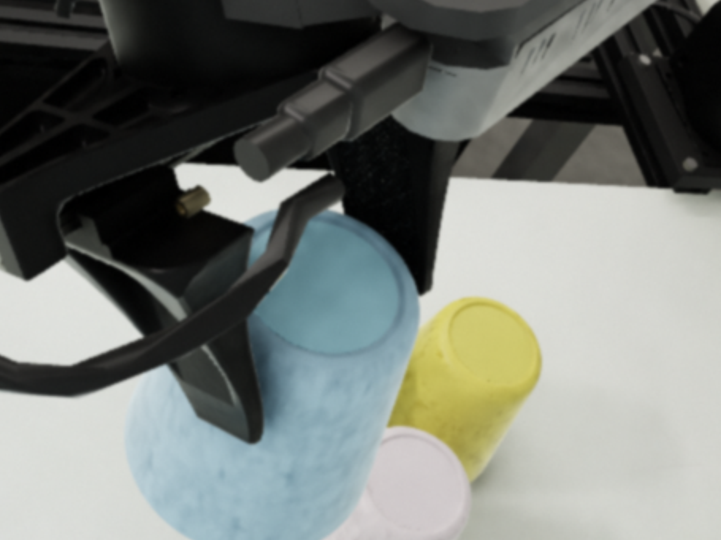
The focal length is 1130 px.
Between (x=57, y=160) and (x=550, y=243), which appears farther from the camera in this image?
(x=550, y=243)

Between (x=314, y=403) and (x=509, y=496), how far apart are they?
34.3 centimetres

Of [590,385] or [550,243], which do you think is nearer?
[590,385]

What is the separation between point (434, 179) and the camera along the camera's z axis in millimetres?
284

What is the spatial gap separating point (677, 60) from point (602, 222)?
0.155m

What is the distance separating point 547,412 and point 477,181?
163 millimetres

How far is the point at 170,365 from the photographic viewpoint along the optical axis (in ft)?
0.890

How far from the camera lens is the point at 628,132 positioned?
0.824 metres

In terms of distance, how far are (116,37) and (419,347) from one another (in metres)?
0.329

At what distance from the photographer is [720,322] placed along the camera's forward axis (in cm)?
72.2

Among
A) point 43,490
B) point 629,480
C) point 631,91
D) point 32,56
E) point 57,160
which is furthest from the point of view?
point 631,91

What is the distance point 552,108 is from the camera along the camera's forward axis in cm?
84.6

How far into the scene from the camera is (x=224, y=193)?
635mm

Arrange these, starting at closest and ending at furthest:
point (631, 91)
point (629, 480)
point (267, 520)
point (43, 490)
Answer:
point (267, 520)
point (43, 490)
point (629, 480)
point (631, 91)

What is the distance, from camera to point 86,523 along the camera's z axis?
50.5 cm

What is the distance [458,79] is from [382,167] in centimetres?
12.0

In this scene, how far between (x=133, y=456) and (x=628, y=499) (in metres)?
0.370

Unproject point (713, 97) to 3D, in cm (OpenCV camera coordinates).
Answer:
(24.2, -11.8, 76.2)

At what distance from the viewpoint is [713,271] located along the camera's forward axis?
0.747 m

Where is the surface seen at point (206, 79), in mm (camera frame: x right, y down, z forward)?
(-30, -37, 221)

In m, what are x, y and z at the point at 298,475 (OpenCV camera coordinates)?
(-0.016, 0.054, 0.294)

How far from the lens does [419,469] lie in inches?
18.87
